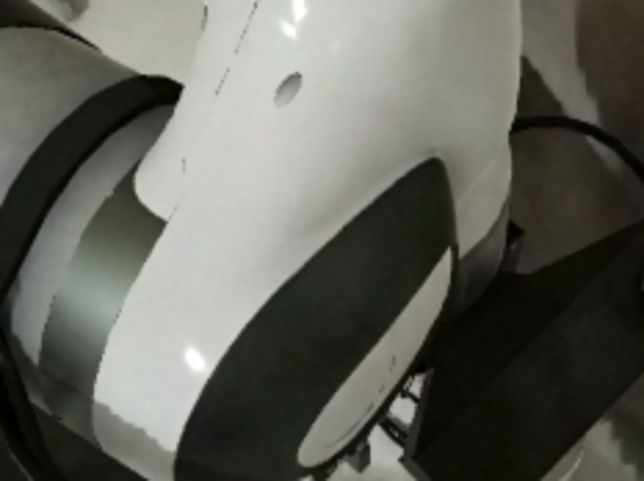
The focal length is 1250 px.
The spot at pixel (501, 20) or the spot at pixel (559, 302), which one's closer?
The spot at pixel (501, 20).
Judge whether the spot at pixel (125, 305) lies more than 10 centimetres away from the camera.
Yes.
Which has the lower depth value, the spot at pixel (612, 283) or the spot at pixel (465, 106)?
The spot at pixel (465, 106).
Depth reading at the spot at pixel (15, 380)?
31.1 centimetres.
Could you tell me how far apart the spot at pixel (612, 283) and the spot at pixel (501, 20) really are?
14.8 centimetres.
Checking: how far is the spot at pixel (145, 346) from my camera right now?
29.8 centimetres.
